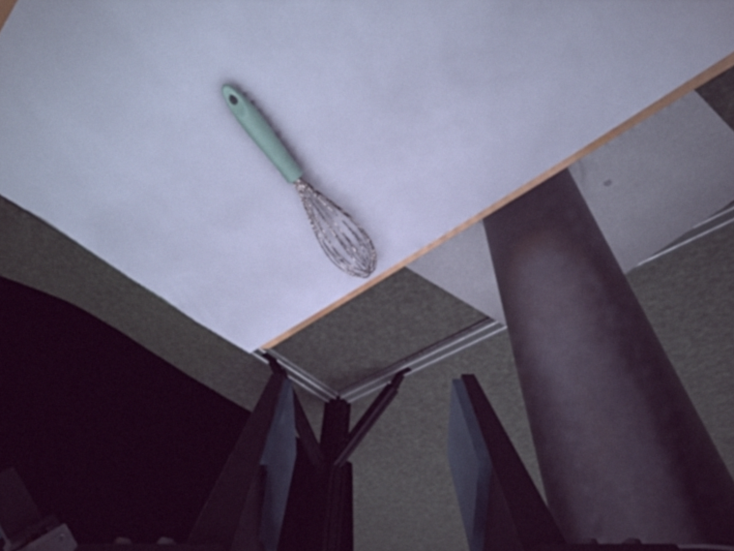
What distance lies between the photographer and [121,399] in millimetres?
1659

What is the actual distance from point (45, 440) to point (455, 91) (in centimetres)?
150.6

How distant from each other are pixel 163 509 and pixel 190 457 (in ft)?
0.67

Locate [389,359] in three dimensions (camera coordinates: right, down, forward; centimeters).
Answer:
(8.5, 32.0, 183.3)

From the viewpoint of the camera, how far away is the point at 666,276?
149.6cm

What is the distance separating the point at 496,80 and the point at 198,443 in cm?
172.8

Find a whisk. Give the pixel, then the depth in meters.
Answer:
(250, 117), 0.526 meters

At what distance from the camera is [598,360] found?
46.8 cm

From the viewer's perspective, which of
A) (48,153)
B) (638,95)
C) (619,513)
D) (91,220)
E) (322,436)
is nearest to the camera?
(619,513)

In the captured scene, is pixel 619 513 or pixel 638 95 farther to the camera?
pixel 638 95

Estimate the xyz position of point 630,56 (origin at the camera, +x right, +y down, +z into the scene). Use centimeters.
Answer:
(26.6, -22.1, 48.6)

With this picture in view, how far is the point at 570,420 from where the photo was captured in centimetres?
44.7

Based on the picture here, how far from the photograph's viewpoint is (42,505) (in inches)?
50.83

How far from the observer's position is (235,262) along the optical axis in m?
0.70

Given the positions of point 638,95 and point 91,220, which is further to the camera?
point 91,220

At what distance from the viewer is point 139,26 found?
489 millimetres

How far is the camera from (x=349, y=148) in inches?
22.35

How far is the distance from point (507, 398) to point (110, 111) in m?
1.79
